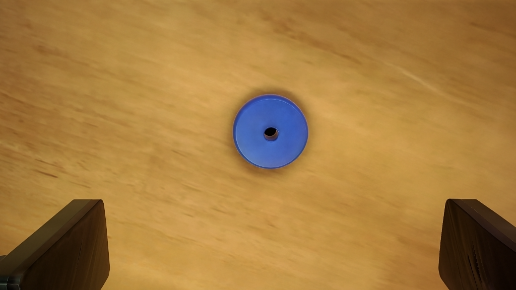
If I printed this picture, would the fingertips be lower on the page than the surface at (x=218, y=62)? Yes.
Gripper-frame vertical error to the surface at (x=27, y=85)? Up 2.6 centimetres.
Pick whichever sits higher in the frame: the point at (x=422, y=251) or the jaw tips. The jaw tips.
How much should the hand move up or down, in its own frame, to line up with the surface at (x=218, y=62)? Up 3.8 centimetres.
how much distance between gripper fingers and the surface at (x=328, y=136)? 10.9 centimetres.
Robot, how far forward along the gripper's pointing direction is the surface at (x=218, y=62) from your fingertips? 10.4 centimetres.
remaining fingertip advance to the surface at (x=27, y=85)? 10.4 centimetres.
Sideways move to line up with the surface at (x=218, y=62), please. Left 2.4 centimetres.
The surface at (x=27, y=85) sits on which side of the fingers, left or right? Left.
